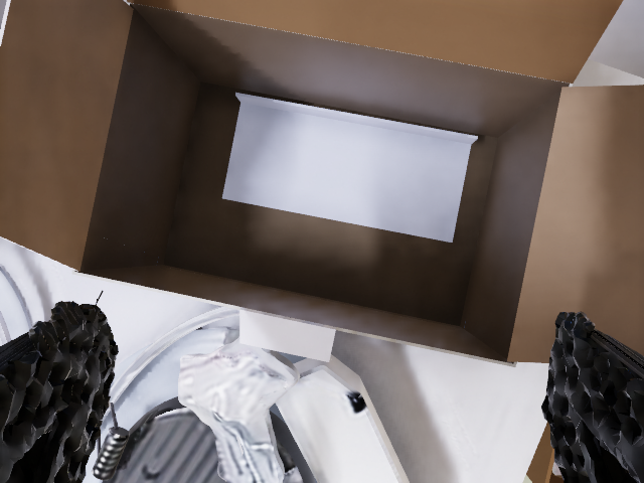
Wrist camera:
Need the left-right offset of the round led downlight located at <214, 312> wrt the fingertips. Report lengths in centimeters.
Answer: 4.1 centimeters left
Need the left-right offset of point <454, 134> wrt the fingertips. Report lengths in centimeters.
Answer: 4.4 centimeters right
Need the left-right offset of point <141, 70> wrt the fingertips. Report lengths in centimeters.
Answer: 5.6 centimeters left
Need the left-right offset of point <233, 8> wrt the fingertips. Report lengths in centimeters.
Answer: 2.5 centimeters left
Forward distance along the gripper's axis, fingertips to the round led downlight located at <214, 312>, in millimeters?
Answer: 81 millimeters
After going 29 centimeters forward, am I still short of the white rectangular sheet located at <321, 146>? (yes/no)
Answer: No
